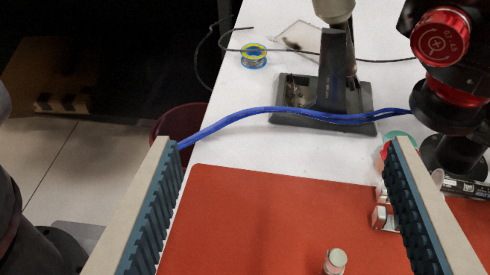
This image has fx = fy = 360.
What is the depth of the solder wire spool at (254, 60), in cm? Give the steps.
Actual size ≈ 4.0 cm
Opposite edges: (240, 60), (267, 60)
Size in pixels = 267 - 240 = 27 px
Distance = focal length × actual size / size in pixels = 360 × 4.0 / 27 = 53.3 cm
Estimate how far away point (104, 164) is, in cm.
128.6
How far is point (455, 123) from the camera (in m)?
0.306
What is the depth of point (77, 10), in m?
1.662
